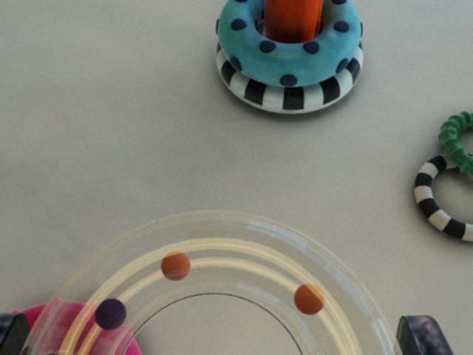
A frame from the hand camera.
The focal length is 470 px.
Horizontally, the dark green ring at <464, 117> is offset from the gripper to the right.
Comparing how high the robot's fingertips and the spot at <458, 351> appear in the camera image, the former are higher.
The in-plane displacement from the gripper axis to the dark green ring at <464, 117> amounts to 15.6 cm to the right and 2.8 cm down.
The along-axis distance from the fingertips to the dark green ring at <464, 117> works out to 20.3 cm.
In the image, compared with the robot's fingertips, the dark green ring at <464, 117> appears higher.
